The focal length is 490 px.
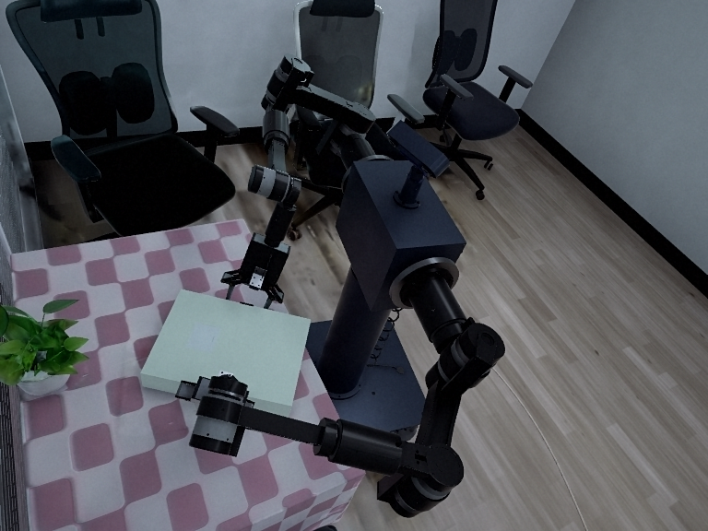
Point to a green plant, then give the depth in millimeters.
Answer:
[42,373], 956 millimeters

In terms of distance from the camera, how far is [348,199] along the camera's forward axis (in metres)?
1.283

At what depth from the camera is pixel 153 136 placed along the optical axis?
7.148 feet

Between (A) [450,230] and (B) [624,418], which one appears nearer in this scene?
(A) [450,230]

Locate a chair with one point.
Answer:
[112, 156]

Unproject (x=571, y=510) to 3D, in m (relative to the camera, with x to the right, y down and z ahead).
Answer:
(0.846, 0.954, 1.925)

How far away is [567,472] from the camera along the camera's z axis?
2.031 metres

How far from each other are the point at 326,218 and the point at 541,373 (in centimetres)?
136.1

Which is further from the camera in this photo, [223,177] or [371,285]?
[223,177]

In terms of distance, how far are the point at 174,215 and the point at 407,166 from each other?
39.84 inches

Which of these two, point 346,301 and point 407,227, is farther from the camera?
point 346,301

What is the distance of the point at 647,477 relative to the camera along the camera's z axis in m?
2.099

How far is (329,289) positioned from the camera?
2.403 m

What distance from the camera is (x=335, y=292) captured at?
2.395 m

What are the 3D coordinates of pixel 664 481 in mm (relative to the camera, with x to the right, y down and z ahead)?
(1322, 921, 2105)

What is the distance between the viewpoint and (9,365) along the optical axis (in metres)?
0.911

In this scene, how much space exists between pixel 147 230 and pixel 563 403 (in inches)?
76.17

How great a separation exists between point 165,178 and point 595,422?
7.029 ft

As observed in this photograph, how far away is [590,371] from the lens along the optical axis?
2430 millimetres
